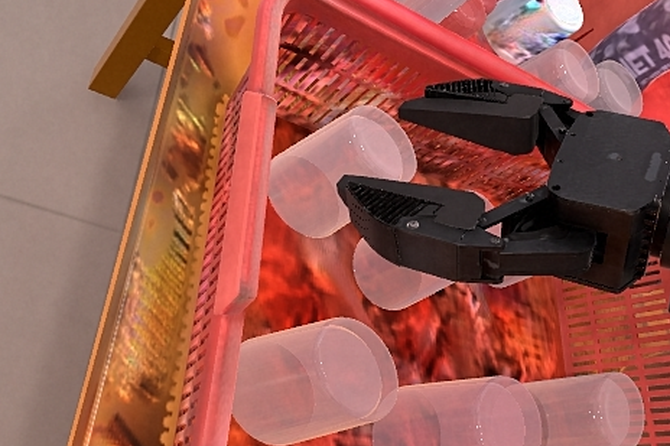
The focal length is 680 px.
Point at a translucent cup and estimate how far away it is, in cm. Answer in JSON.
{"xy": [468, 445], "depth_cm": 37.0}
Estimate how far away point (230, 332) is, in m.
0.289
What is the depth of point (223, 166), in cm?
42.7
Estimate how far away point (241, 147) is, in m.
0.327
